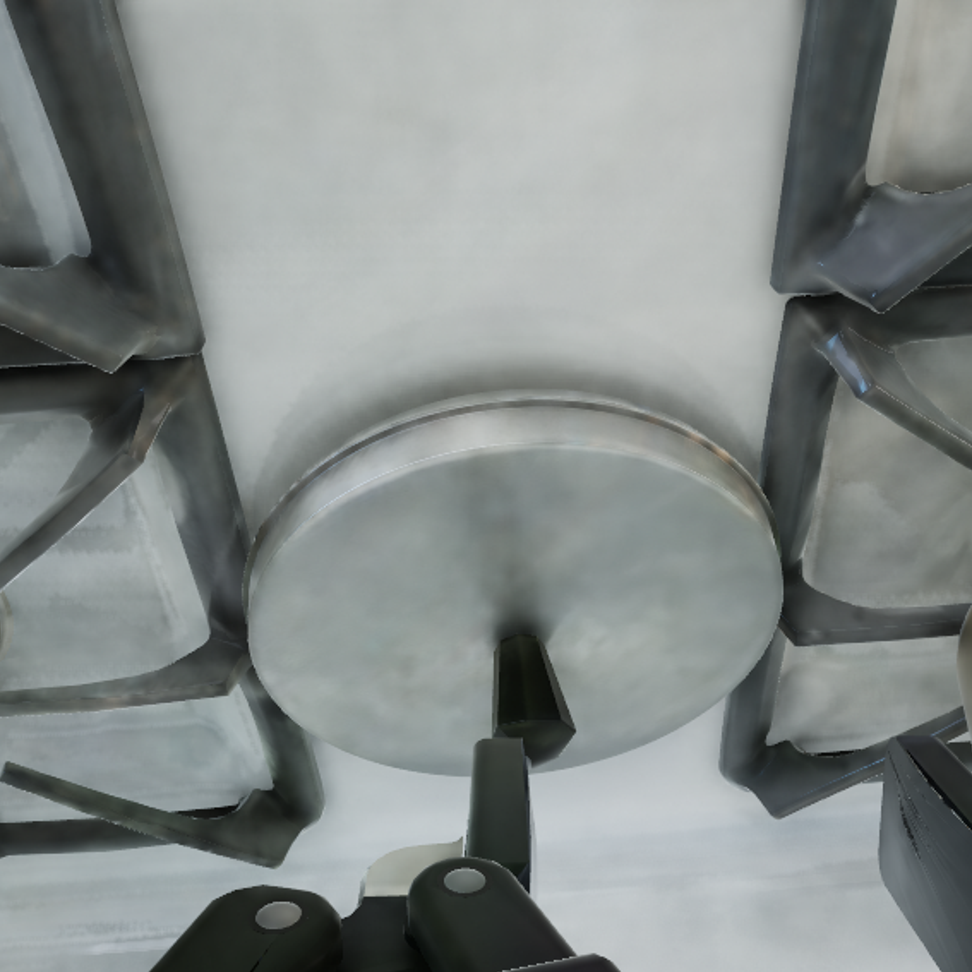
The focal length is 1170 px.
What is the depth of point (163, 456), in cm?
31.7
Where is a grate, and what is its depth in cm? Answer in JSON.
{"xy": [127, 398], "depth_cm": 29.5}
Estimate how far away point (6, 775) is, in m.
0.378
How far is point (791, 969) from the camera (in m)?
0.445
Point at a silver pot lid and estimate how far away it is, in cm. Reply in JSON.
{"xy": [408, 599], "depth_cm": 31.9}
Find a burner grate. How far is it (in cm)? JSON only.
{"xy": [892, 230], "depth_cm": 26.3}
